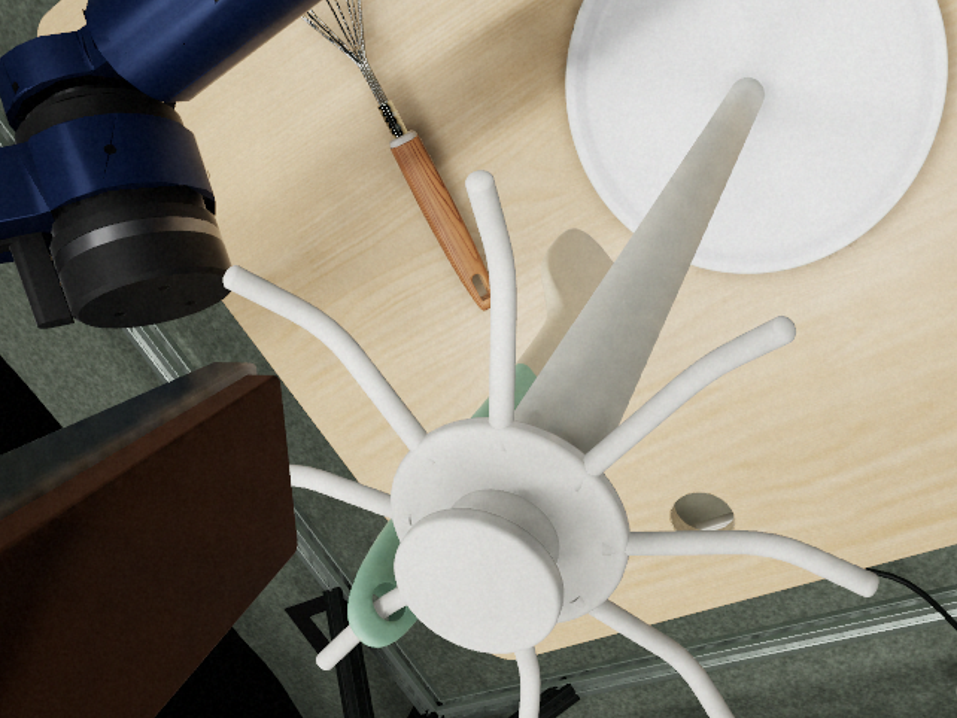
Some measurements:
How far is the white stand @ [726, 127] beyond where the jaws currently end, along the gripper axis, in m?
0.291 m.

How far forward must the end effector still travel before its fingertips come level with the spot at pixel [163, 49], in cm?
23.7 cm.

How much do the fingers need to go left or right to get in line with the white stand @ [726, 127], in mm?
Right: 33 mm.

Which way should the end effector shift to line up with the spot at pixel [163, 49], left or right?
Left.

